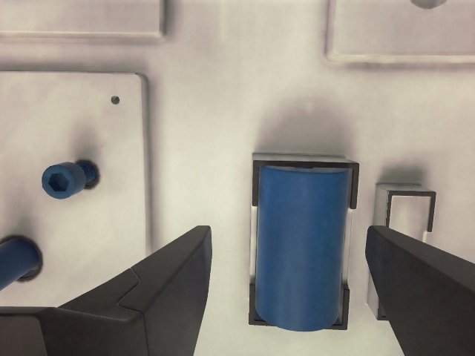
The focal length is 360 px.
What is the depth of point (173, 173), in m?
0.152
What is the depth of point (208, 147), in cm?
14.9
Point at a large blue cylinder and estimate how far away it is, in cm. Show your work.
Pixel: (295, 200)
Edges: (298, 331), (304, 166)
Apparent size = sqrt((304 - 298)^2 + (331 - 166)^2) = 165 px
Physical size: about 5.9 cm
Distance = focal length * physical size / apparent size = 360 * 5.9 / 165 = 12.9 cm
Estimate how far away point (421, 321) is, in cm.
7.6
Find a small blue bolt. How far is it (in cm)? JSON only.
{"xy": [72, 178], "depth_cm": 12.5}
